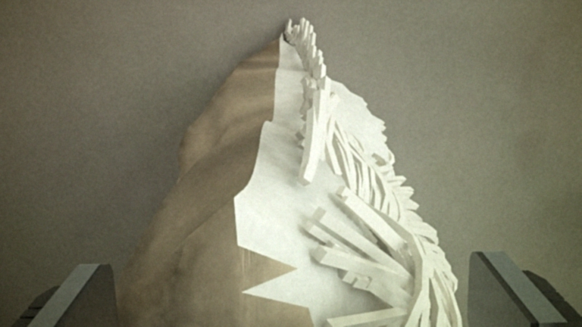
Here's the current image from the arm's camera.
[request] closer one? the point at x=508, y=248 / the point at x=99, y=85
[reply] the point at x=99, y=85
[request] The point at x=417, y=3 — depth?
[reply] 53.8 cm
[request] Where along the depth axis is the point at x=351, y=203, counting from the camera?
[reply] 18.0 cm
